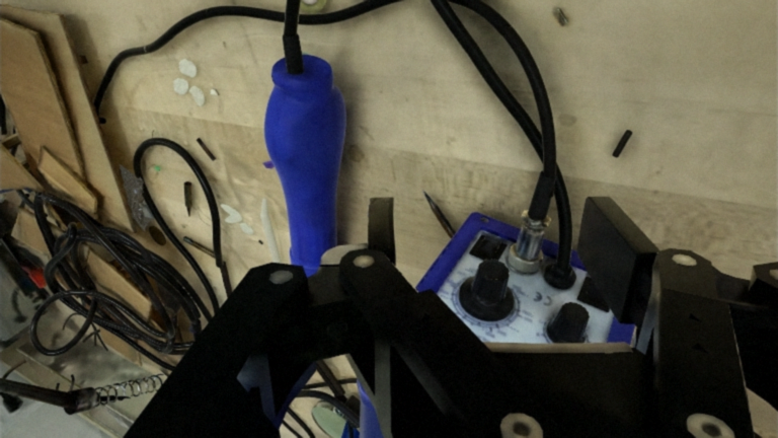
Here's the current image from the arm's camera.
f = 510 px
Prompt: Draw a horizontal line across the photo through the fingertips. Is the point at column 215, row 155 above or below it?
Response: above

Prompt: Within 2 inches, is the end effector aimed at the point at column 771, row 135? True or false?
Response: false

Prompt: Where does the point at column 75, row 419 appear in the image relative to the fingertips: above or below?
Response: below

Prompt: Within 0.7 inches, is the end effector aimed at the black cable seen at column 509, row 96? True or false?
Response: false

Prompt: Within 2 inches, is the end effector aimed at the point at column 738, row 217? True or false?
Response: false

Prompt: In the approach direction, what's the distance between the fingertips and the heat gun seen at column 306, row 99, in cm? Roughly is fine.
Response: ~12 centimeters

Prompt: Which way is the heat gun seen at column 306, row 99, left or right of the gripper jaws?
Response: left

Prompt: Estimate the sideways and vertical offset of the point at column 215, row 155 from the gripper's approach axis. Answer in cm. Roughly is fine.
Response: 17 centimeters to the left and 6 centimeters down

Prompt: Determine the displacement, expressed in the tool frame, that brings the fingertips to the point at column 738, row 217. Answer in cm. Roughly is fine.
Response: 13 centimeters to the right, 3 centimeters down and 6 centimeters forward

